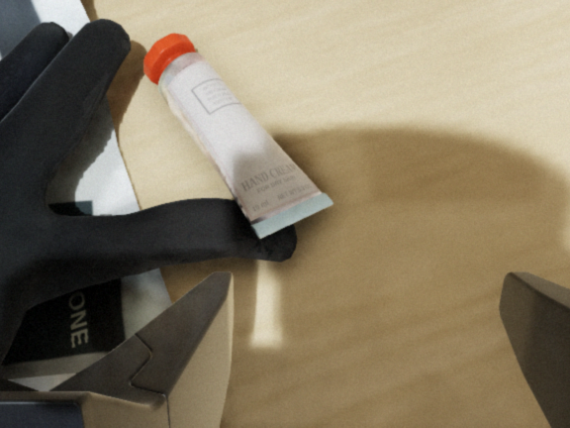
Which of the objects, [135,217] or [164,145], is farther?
[164,145]

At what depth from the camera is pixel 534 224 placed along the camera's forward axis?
0.603 ft

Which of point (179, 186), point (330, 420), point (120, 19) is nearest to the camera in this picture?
point (330, 420)

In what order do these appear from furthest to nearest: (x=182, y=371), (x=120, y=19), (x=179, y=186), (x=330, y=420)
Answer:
(x=120, y=19)
(x=179, y=186)
(x=330, y=420)
(x=182, y=371)

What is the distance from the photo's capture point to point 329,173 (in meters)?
0.189

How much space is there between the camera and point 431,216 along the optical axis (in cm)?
18.4

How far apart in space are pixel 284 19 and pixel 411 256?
103mm

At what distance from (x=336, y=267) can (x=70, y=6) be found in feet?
0.429

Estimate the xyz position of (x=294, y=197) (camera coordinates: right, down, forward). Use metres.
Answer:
(0.003, -0.005, 0.174)

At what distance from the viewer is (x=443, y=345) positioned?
0.169 metres

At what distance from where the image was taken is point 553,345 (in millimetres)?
100

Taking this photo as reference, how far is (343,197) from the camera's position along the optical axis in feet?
0.610

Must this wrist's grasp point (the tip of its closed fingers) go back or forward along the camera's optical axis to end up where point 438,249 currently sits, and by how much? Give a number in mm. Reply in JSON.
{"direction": "forward", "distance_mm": 60}

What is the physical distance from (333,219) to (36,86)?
10.2 centimetres

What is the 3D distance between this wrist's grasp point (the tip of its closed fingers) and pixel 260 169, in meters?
0.064

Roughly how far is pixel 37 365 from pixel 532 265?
15.5 cm

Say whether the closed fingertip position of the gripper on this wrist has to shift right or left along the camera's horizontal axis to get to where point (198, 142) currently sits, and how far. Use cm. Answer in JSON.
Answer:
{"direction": "left", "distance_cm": 4.6}

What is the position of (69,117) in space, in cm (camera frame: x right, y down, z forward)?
(-6.4, -2.9, 16.2)

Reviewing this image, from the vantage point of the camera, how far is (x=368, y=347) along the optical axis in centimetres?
16.8

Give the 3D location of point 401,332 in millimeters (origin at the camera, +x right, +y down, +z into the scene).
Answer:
(35, 36, 170)

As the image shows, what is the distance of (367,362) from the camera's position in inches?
6.55

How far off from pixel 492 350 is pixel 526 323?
0.065m

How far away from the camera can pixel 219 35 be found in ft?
0.688

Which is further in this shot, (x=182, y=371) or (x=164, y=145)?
(x=164, y=145)

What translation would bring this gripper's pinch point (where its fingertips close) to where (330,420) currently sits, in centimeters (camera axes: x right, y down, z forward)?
(-0.5, 4.2, 4.0)

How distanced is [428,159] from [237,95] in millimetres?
71

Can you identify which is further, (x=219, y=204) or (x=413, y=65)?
(x=413, y=65)
